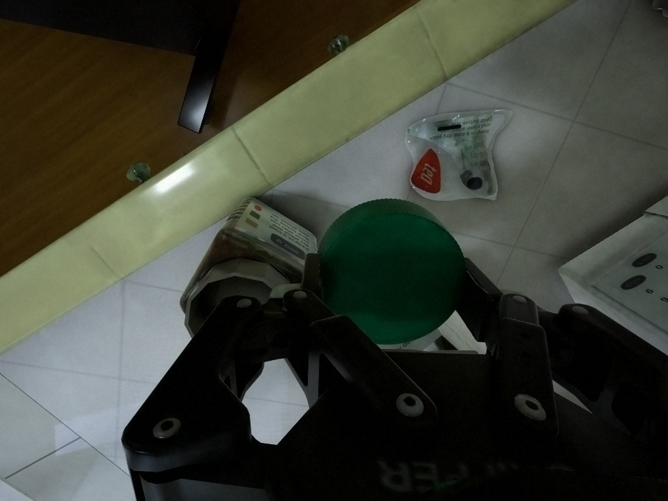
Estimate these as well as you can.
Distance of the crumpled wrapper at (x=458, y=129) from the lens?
The crumpled wrapper at (x=458, y=129) sits about 271 millimetres away.

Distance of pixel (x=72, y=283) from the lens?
Pixel (x=72, y=283) sits about 303 millimetres away.

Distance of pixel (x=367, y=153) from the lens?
Pixel (x=367, y=153) sits about 280 millimetres away.

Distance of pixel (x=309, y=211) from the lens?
Pixel (x=309, y=211) sits about 295 millimetres away.

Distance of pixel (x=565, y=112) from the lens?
Pixel (x=565, y=112) sits about 277 millimetres away.

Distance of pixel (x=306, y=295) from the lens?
Pixel (x=306, y=295) sits about 121 millimetres away.

